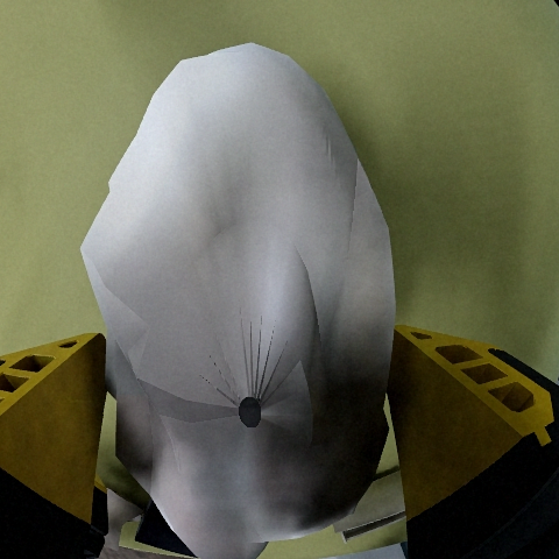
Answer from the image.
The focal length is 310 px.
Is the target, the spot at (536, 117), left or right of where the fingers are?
Right.
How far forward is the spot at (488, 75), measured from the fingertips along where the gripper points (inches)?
5.5 inches.
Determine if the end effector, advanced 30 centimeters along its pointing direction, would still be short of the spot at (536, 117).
No.
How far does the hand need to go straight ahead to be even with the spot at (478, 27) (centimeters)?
15.6 centimeters.
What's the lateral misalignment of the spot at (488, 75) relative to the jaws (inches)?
7.6 inches to the right.
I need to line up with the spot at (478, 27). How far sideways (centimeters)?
19.1 centimeters to the right.
